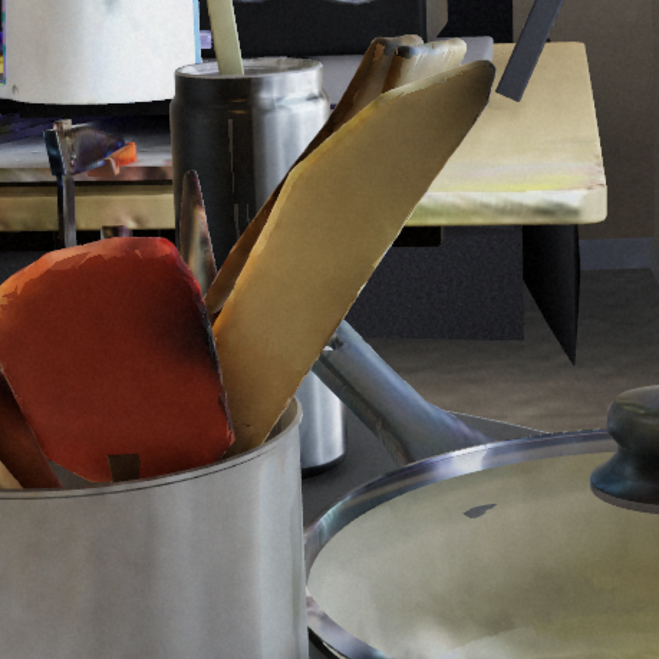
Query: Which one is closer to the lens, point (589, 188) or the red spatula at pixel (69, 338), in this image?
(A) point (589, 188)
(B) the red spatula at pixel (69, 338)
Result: B
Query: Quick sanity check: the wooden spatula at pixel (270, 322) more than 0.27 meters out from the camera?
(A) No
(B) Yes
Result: B
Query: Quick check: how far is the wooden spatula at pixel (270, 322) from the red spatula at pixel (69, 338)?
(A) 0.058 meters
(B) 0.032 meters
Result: A
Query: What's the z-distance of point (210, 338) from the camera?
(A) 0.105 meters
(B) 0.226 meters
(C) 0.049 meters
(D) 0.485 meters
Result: D
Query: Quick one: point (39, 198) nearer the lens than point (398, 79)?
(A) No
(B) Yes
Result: A
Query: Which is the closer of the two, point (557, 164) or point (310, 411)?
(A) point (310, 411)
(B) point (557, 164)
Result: A
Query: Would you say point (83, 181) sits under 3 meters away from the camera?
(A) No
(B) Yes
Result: B
